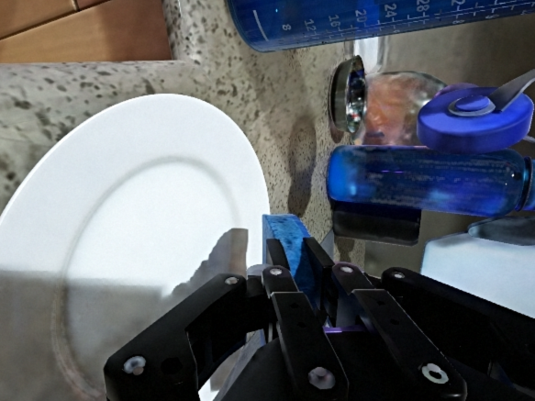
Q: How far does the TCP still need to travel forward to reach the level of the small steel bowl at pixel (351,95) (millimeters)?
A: Around 383 mm.
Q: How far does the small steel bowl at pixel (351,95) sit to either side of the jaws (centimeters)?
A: Right 17.2 cm.
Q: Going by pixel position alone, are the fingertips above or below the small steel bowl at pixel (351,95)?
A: Below.
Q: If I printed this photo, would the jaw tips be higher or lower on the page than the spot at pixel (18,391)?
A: Higher.
